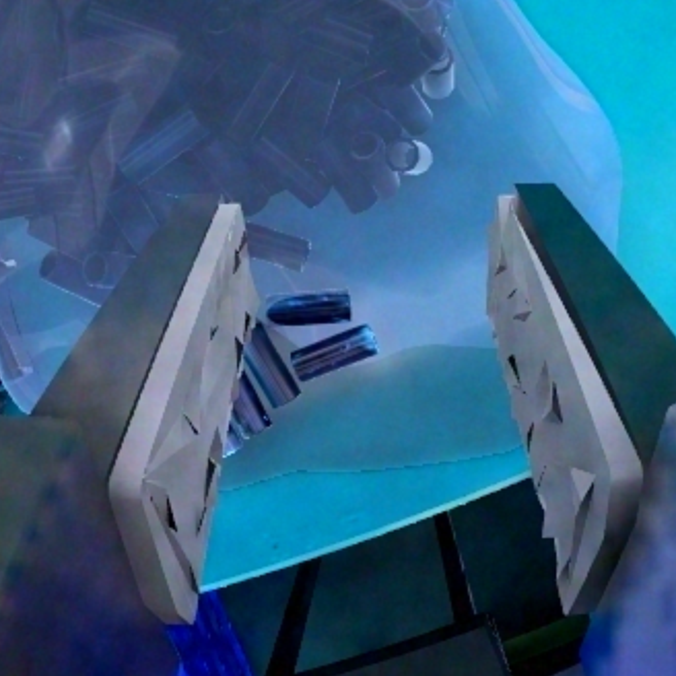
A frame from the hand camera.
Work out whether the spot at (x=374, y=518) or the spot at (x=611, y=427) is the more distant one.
Farther: the spot at (x=374, y=518)

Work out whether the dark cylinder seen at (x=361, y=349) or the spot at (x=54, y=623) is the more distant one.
Farther: the dark cylinder seen at (x=361, y=349)

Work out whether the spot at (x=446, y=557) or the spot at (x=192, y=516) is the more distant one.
Farther: the spot at (x=446, y=557)

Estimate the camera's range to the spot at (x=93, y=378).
Depth: 1.7 inches.

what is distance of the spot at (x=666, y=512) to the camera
1.2 inches, roughly.

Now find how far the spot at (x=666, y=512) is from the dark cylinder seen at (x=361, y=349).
8.5 inches

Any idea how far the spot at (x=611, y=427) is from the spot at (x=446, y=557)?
They're about 32.4 inches apart.

